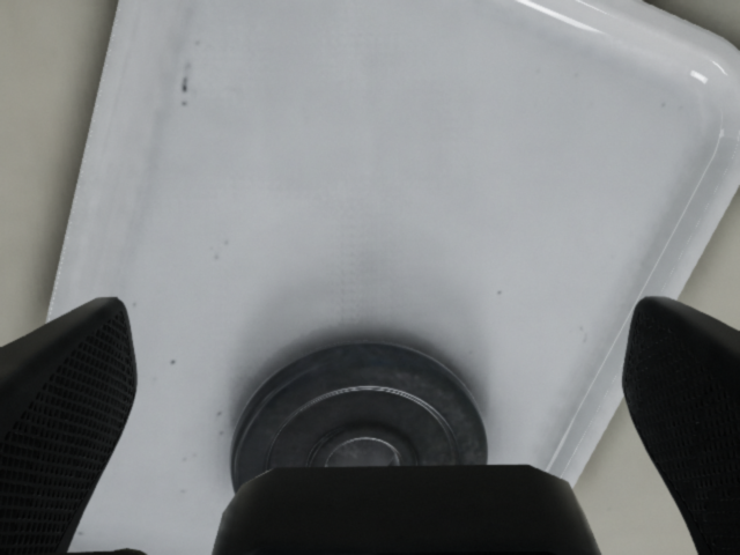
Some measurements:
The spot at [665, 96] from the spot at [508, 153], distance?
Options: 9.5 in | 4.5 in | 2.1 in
2.1 in

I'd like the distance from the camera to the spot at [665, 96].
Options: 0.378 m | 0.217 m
0.217 m

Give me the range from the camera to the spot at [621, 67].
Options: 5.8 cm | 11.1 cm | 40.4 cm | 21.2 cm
21.2 cm

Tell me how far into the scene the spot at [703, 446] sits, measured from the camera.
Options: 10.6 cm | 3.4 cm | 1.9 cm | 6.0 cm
10.6 cm

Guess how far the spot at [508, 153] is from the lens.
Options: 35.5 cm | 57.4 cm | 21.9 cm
21.9 cm

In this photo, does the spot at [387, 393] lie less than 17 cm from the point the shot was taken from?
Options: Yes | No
No

